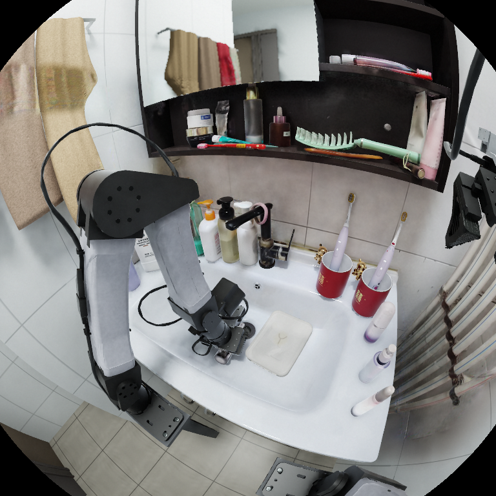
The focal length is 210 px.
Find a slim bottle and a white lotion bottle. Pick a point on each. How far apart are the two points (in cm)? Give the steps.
Slim bottle: pixel (360, 409), depth ≈ 24.6 cm
White lotion bottle: pixel (207, 237), depth ≈ 61.0 cm
Difference across the image ≈ 43.4 cm
Depth difference = 61.0 - 24.6 = 36.4 cm
Total distance = √(difference across the image² + depth difference²) = √(43.4² + 36.4²) = 56.6 cm
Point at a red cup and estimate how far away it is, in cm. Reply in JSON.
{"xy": [330, 288], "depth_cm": 48.6}
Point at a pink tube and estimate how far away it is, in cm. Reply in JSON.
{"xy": [436, 123], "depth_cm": 20.7}
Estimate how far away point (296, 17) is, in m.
0.203
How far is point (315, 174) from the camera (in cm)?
49.6
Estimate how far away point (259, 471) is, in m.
0.606
